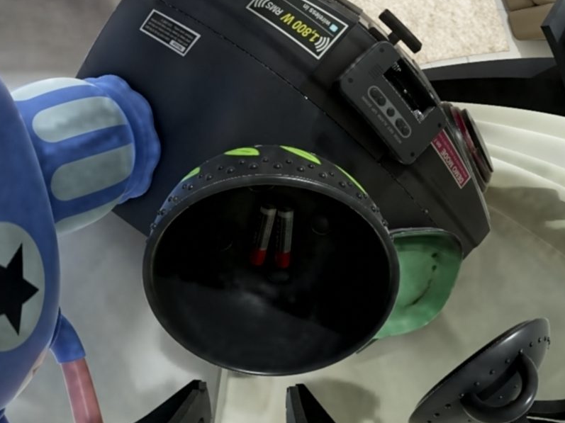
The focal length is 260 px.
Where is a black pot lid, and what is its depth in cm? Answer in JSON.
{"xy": [519, 357], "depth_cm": 7.2}
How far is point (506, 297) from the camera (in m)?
0.20
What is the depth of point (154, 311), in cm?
11.2
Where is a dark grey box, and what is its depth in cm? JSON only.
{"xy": [376, 105], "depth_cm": 16.9}
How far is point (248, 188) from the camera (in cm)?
17.1
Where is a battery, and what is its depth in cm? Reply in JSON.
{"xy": [261, 246], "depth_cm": 17.5}
